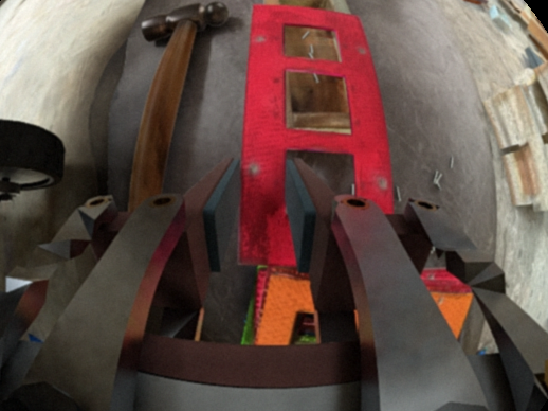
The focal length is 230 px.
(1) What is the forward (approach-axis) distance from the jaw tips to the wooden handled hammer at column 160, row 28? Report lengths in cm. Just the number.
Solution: 13.5
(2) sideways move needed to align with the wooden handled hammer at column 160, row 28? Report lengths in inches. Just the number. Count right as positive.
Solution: -4.4
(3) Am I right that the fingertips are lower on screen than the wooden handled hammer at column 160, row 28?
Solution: yes
